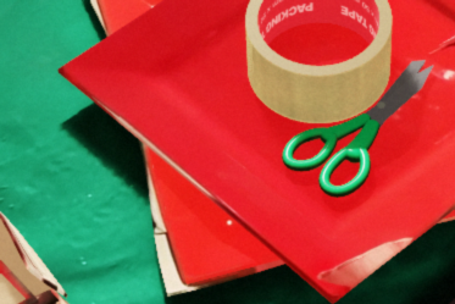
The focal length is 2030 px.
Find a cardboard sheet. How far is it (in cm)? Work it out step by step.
Pixel: (16, 260)
Edges: (12, 271), (35, 252)
Apparent span = √((35 − 12)² + (271 − 252)²) = 30 px
Physical span ≈ 1.7 cm
Distance = focal length × physical span / apparent span = 2030 × 1.7 / 30 = 115.0 cm
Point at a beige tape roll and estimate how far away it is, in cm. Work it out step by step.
Pixel: (292, 90)
Edges: (247, 61), (390, 61)
Apparent span = 390 − 247 = 143 px
Physical span ≈ 8.9 cm
Distance = focal length × physical span / apparent span = 2030 × 8.9 / 143 = 126.3 cm
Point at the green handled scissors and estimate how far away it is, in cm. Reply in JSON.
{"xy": [387, 101], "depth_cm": 127.7}
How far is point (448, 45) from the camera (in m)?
1.311
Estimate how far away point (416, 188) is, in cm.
123.4
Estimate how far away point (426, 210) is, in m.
1.219
